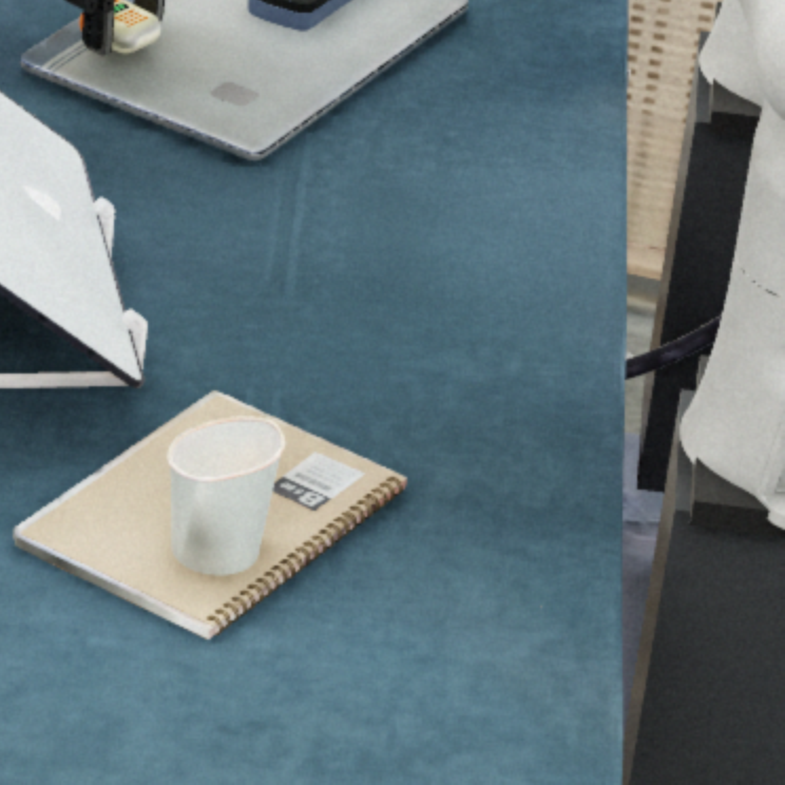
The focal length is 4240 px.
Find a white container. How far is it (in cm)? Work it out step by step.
Position in the image: (226, 539)
Endpoints: (196, 571), (233, 417)
Apparent span = √((233 − 196)² + (571 − 417)²) = 158 px
Physical span ≈ 9.7 cm
Depth = focal length × physical span / apparent span = 4240 × 9.7 / 158 = 260.3 cm
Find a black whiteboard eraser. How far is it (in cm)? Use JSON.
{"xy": [298, 1], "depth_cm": 313.3}
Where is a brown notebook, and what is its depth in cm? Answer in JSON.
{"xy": [98, 539], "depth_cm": 260.2}
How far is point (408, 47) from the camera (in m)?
3.140
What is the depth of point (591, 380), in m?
2.801
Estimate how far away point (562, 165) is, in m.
3.032
